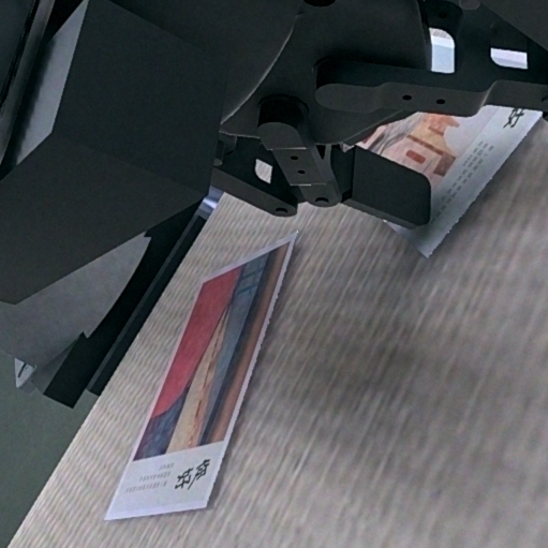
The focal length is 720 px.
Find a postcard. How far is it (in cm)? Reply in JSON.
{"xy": [251, 291], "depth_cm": 36.7}
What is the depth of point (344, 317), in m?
0.295
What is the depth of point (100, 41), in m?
0.108
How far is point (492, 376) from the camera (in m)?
0.216
